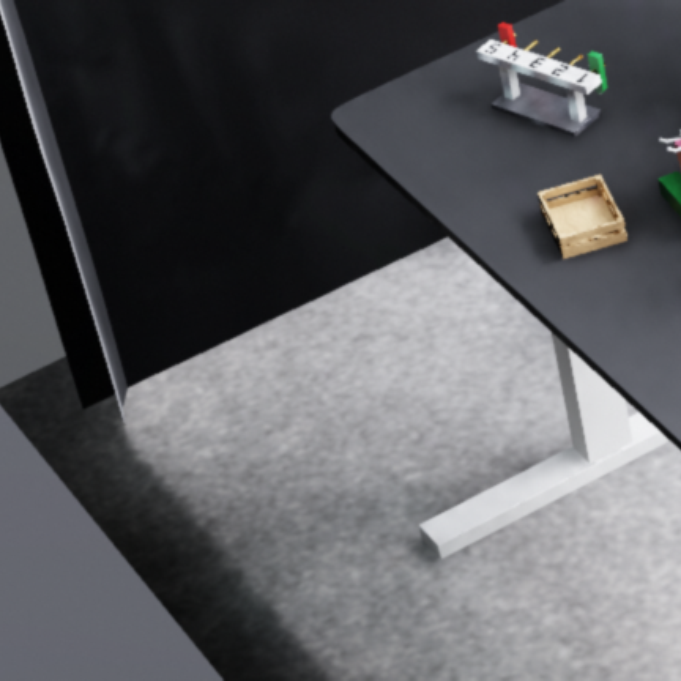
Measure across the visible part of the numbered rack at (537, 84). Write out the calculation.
Physical size ≈ 9.8 cm
Edge pixels: (526, 120), (548, 55)
Apparent size = sqrt((548 - 526)^2 + (120 - 55)^2) = 69 px
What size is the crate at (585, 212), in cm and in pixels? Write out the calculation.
Physical size ≈ 9.7 cm
Edge pixels: (547, 226), (617, 206)
Apparent size = sqrt((617 - 547)^2 + (226 - 206)^2) = 73 px
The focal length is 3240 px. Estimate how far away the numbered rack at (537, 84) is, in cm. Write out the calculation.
Depth = focal length * physical size / apparent size = 3240 * 9.8 / 69 = 460.2 cm
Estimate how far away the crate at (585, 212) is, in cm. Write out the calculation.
Depth = focal length * physical size / apparent size = 3240 * 9.7 / 73 = 430.5 cm
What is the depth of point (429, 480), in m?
5.136
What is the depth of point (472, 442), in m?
5.190
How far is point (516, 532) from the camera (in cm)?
500.4
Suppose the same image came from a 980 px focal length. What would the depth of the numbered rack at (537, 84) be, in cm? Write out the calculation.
Depth = focal length * physical size / apparent size = 980 * 9.8 / 69 = 139.2 cm
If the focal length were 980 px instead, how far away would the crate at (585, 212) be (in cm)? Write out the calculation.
Depth = focal length * physical size / apparent size = 980 * 9.7 / 73 = 130.2 cm
